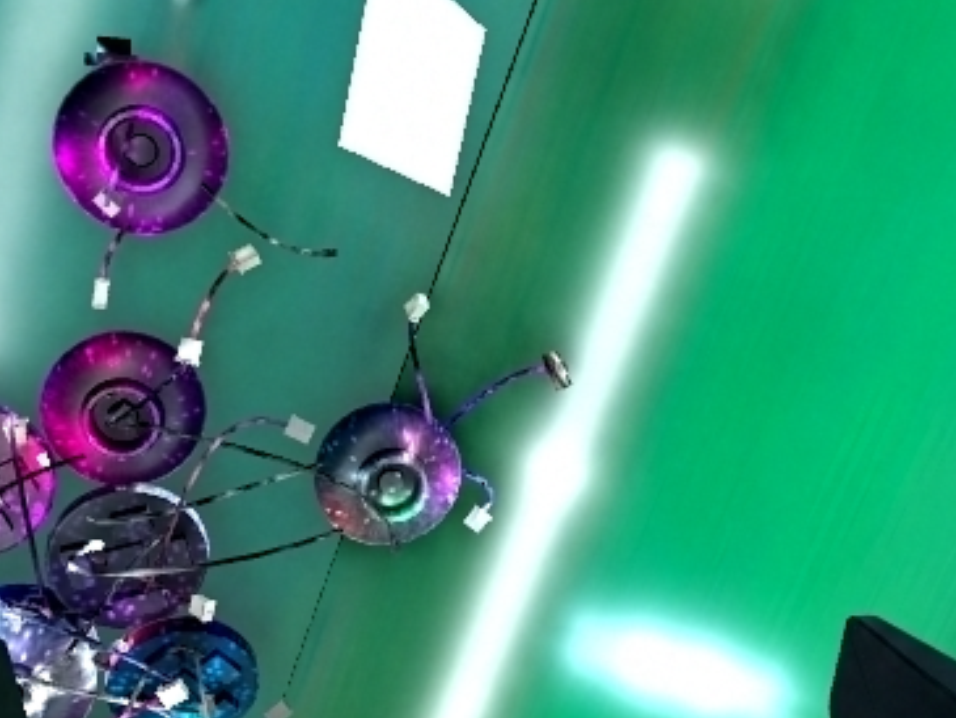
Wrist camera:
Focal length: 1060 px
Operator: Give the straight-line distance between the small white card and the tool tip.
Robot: 200 mm.
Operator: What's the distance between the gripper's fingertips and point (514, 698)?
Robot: 237 mm.
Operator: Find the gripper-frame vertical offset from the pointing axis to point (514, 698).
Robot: Down 166 mm.
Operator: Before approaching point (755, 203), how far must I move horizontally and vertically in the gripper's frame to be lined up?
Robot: Right 97 mm, down 17 mm.
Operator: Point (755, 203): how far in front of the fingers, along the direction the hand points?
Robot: 213 mm.
